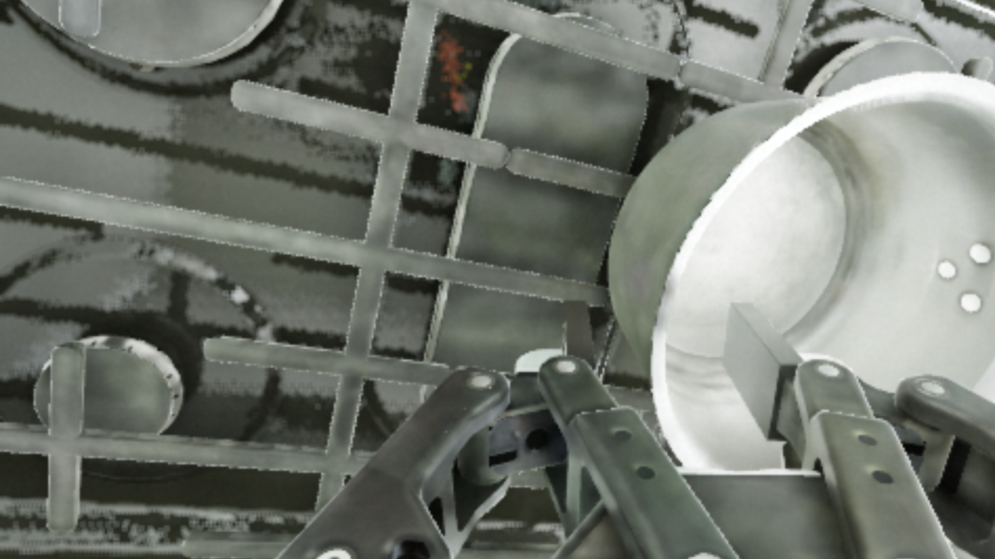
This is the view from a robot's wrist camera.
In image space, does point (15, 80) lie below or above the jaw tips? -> Point (15, 80) appears above the jaw tips in the camera image.
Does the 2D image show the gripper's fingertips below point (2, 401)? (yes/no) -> No.
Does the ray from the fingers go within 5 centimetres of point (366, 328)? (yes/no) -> no
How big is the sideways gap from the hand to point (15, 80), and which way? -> The TCP must translate sideways to align with point (15, 80), by 25.5 centimetres left.
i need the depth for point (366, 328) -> The distance between the lens and point (366, 328) is 22.7 centimetres.
